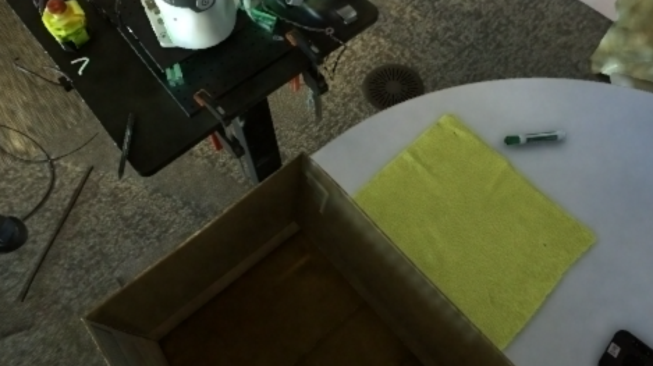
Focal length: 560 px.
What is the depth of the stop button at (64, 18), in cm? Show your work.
Real size ≈ 11.1 cm
Edge pixels: (50, 0), (85, 44)
Apparent size = sqrt((85 - 50)^2 + (44 - 0)^2) = 56 px
Depth = focal length * real size / apparent size = 560 * 11.1 / 56 = 111.0 cm
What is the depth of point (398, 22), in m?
2.28
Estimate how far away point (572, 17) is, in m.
2.24
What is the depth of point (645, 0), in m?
1.25
